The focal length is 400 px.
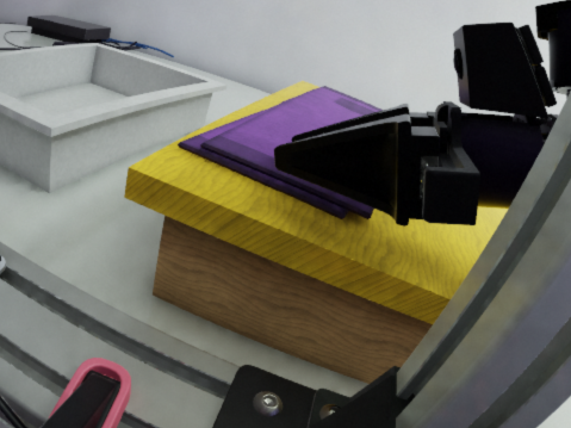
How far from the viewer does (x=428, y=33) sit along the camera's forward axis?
844 millimetres

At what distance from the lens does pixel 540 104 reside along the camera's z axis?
0.166m

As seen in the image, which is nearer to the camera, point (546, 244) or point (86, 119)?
point (546, 244)

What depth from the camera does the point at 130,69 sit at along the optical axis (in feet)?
1.976

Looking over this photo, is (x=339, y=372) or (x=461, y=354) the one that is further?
(x=339, y=372)

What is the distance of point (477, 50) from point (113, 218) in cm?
31.1

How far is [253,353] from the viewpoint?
0.258 metres

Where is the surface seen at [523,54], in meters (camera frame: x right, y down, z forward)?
(0.116, -0.081, 0.161)

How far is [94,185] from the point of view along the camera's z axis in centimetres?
37.1

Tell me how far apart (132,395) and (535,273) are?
0.168 m

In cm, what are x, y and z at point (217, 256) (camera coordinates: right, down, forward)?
(-4.3, 2.7, 24.5)

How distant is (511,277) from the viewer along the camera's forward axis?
92 millimetres

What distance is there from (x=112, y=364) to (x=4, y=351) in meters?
0.067

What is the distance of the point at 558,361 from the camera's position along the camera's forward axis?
0.087 metres

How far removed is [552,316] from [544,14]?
0.187 metres

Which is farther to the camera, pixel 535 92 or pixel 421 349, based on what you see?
pixel 535 92

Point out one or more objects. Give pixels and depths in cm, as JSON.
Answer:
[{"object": "black box", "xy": [54, 26], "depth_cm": 88.9}, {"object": "tub", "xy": [106, 112], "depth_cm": 34.7}]

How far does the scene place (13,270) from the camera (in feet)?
0.638
